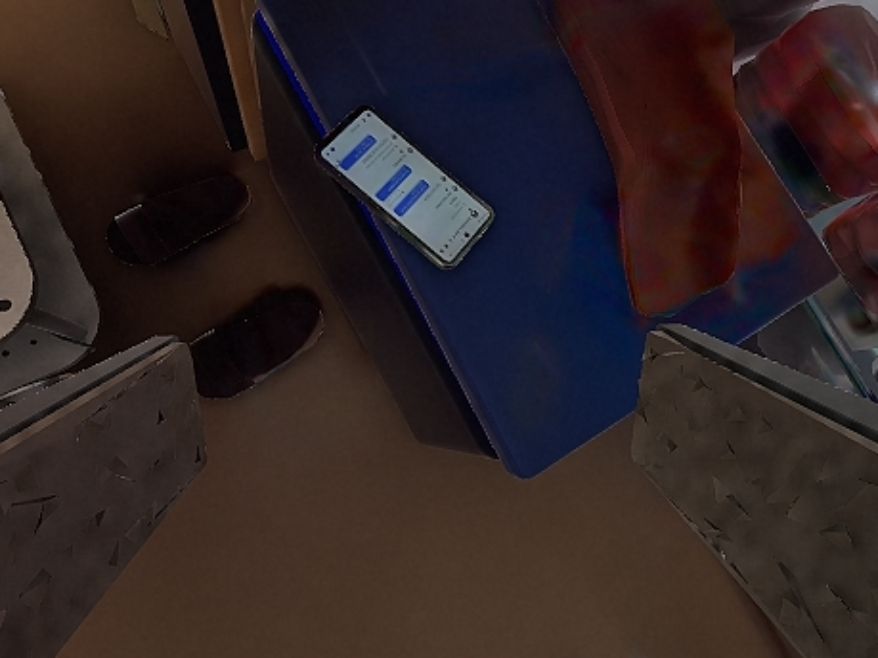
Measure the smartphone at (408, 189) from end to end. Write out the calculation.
Actual span ≈ 17.0 cm
Endpoints: (334, 127), (473, 244)
Span in the image = √((473 - 334)² + (244 - 127)²) = 182 px
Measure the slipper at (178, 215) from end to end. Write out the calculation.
Actual span ≈ 24.7 cm
Endpoints: (110, 250), (244, 183)
Span in the image = √((244 - 110)² + (250 - 183)²) = 150 px
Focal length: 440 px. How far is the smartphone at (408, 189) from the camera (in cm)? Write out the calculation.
Depth = focal length × actual span / span in the image = 440 × 17.0 / 182 = 41.1 cm
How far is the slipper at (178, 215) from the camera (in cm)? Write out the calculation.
Depth = focal length × actual span / span in the image = 440 × 24.7 / 150 = 72.5 cm
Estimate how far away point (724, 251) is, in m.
0.442
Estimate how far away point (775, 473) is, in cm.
4.8
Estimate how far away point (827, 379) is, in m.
0.706
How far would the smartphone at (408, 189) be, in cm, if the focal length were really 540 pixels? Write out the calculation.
Depth = focal length × actual span / span in the image = 540 × 17.0 / 182 = 50.4 cm
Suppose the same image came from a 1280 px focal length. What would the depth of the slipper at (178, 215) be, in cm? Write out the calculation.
Depth = focal length × actual span / span in the image = 1280 × 24.7 / 150 = 210.8 cm
